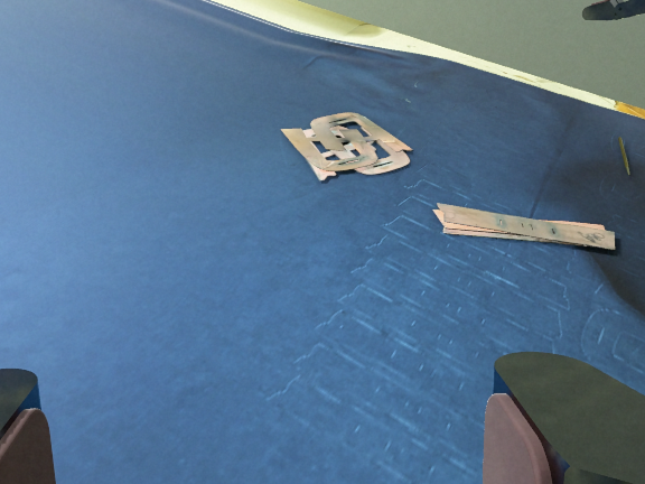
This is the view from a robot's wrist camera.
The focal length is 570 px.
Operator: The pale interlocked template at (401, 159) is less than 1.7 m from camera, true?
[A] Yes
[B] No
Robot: [A] Yes
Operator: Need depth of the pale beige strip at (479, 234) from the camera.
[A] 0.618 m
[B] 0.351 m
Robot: [A] 0.618 m
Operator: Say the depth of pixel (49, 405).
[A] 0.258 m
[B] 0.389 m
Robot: [B] 0.389 m
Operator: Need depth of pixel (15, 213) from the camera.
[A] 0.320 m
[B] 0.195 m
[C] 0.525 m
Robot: [C] 0.525 m
